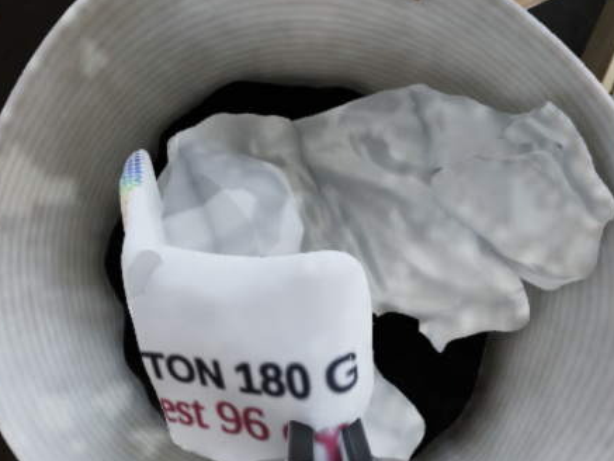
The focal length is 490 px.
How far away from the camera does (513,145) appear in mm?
271

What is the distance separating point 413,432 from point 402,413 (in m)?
0.019

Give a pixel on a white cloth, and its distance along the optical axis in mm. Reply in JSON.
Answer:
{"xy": [437, 208], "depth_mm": 315}

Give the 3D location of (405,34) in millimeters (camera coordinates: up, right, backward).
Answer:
(127, 62, -293)

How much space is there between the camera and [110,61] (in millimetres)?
287

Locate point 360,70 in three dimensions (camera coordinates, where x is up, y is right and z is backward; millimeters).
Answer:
(126, 41, -370)

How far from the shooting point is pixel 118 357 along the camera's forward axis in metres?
0.408

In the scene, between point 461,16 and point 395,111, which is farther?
point 395,111

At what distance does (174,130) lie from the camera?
0.399 metres

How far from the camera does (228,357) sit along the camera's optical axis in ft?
0.512

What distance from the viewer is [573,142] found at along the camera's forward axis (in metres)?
0.226

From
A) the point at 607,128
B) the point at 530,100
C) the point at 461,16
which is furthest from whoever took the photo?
the point at 530,100

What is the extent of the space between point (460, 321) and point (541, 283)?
2.81 inches

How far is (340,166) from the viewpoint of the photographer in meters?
0.338

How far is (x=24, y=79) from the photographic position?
238mm

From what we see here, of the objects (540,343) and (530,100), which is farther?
(540,343)

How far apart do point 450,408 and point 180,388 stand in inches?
10.78

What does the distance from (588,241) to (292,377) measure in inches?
8.64
